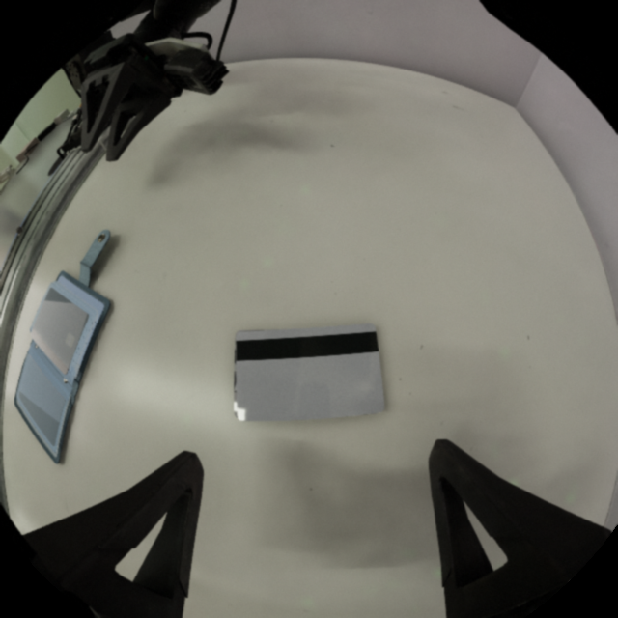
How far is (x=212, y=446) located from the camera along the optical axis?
134mm

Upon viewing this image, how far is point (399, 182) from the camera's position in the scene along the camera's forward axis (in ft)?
0.658

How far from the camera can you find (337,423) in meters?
0.139

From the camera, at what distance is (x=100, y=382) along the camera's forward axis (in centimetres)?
14.6

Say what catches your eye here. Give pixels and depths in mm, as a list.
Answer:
- grey plastic card (324, 372): 146 mm
- blue card holder (76, 303): 155 mm

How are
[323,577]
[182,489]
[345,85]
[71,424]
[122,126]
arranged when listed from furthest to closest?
[345,85] > [122,126] > [71,424] > [323,577] > [182,489]

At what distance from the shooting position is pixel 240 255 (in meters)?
0.177

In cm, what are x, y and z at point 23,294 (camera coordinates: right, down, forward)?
(-36.5, -1.8, 18.6)

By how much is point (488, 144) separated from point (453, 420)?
336 mm

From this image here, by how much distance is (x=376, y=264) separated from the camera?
0.566ft

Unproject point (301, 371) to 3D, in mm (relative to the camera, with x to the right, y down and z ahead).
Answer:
(-4, 36, 147)

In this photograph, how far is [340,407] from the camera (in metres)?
0.139

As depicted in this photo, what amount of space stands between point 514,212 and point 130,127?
0.382m

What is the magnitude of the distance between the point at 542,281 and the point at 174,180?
14.24 inches

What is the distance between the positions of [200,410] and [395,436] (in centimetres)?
11.9

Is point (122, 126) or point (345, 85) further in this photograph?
point (345, 85)

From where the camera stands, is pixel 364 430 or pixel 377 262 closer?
pixel 364 430

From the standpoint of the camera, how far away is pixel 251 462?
0.431ft
